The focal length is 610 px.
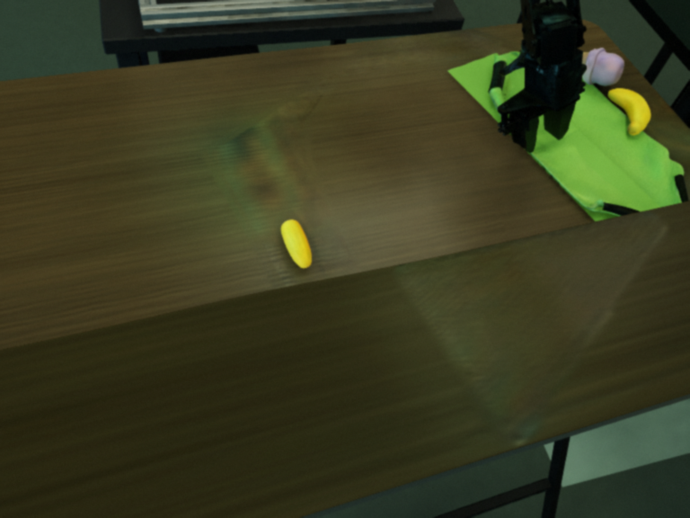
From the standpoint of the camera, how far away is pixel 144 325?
33.9 centimetres

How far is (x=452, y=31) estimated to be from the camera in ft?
2.457

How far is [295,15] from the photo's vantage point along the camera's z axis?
0.779 metres

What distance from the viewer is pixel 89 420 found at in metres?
0.306

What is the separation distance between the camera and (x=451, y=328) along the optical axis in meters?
0.361

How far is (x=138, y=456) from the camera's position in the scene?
11.76 inches

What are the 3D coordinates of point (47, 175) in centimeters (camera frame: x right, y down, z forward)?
(-26.7, -7.4, 55.0)

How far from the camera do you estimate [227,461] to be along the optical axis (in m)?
0.302

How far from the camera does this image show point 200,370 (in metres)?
0.328

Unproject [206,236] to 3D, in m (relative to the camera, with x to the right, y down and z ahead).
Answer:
(-0.120, -0.019, 0.532)

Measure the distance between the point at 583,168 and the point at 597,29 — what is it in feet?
0.886

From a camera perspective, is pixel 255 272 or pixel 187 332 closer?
pixel 187 332

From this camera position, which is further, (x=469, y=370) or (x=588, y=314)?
(x=588, y=314)

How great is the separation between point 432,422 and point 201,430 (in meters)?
0.120

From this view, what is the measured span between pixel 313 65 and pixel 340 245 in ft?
0.811

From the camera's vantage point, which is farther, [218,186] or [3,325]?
[218,186]

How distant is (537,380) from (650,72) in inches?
65.79

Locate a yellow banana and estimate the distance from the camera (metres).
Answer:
(631,100), 0.683 metres
